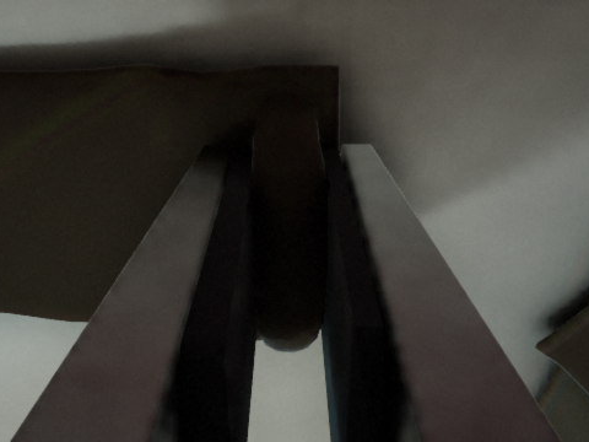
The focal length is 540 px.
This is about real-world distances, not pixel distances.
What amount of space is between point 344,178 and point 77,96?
39 mm

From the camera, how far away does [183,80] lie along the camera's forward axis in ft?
0.229

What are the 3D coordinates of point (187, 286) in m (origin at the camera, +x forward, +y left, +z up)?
(0.041, 0.008, -0.005)

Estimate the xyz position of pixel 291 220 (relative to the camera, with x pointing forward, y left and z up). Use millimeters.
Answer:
(61, 0, 0)

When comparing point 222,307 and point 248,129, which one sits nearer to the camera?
point 222,307

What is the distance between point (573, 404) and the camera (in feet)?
0.347

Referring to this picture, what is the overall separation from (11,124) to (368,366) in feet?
0.212

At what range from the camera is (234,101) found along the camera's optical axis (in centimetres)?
6.8

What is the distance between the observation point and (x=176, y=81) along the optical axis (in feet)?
0.231

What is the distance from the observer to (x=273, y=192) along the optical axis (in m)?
0.061

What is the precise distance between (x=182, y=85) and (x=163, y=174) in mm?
13

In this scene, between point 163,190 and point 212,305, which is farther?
point 163,190

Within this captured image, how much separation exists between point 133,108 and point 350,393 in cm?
5.1

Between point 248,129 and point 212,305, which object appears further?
point 248,129

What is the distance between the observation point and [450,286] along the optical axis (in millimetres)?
42

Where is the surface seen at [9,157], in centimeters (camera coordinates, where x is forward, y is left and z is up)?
(7.9, 4.2, 0.9)

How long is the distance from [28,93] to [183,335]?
0.177 ft

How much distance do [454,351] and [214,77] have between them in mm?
48

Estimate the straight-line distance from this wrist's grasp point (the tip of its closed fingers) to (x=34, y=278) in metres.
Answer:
0.044

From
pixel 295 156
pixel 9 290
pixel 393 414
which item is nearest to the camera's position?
pixel 393 414

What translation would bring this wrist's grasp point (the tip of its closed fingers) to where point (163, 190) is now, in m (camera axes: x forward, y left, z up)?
(0.000, 0.018, 0.005)

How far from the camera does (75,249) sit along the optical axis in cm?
8.5

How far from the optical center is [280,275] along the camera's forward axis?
0.062m

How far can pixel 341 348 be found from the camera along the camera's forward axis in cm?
4.6

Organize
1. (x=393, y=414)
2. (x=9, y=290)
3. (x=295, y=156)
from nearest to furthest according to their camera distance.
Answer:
(x=393, y=414)
(x=295, y=156)
(x=9, y=290)
